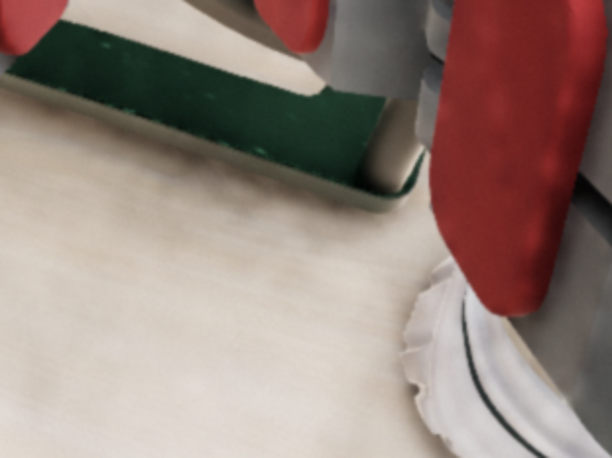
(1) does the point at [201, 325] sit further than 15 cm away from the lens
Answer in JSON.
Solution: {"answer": true}
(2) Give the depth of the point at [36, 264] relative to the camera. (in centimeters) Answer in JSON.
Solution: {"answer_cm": 25.4}
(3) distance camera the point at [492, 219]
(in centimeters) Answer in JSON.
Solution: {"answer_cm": 7.0}
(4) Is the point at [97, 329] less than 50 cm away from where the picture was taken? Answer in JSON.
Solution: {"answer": true}
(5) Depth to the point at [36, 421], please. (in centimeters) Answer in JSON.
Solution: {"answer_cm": 23.6}
